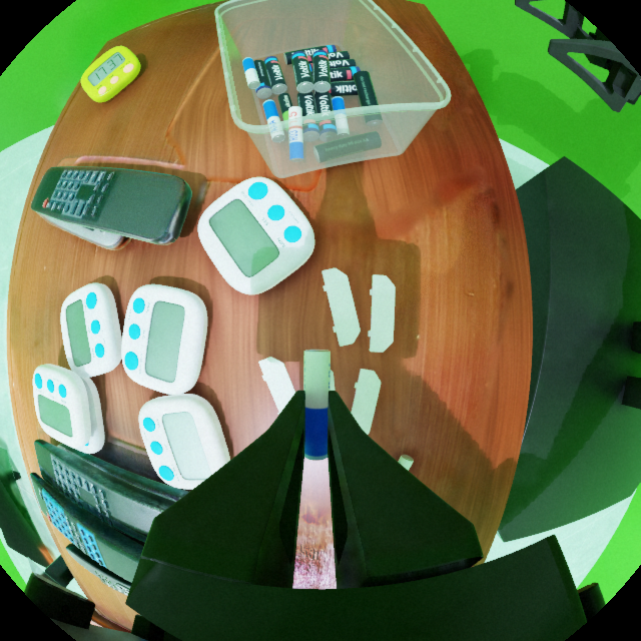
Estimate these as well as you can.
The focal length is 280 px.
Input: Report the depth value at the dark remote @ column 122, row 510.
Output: 14.2cm, roughly.
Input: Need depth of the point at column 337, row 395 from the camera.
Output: Looks like 9.7cm.
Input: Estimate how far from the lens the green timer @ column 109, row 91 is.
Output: 17.4cm.
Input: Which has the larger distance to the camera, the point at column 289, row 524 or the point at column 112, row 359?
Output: The point at column 112, row 359 is further.
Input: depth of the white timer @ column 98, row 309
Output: I'd say 16.5cm.
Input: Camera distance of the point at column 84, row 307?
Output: The depth is 16.5cm.
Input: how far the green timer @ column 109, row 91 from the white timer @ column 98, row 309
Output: Best guess: 26.8cm.
